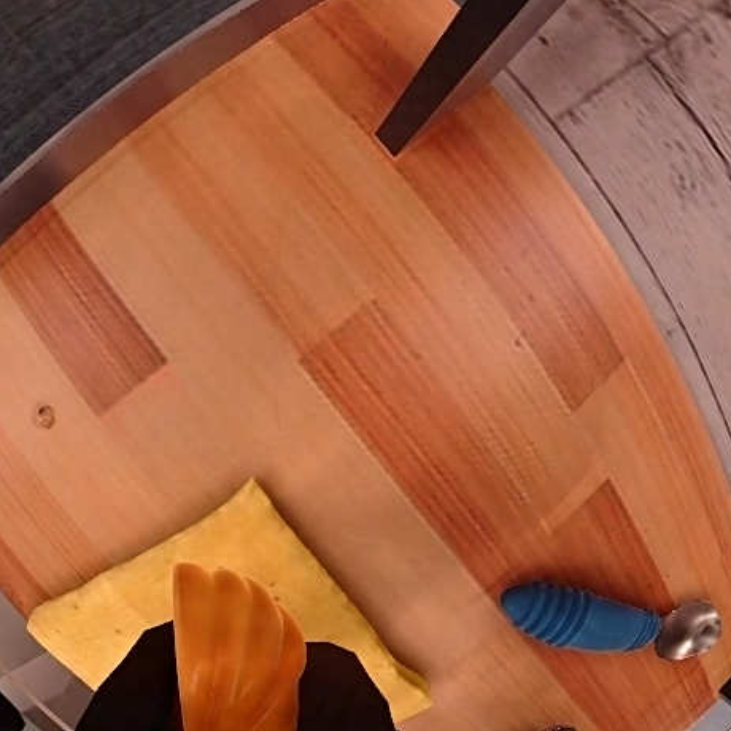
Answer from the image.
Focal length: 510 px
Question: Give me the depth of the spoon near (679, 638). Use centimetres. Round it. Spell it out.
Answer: Nineteen centimetres

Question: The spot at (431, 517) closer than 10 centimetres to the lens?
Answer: No

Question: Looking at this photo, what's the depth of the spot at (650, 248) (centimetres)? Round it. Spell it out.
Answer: Fifteen centimetres

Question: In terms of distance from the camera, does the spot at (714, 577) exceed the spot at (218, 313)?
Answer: Yes

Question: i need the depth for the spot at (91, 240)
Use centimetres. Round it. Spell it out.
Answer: Fourteen centimetres

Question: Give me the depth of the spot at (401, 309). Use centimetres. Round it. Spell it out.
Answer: Fifteen centimetres

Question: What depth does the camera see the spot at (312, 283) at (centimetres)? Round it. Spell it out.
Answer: Fifteen centimetres

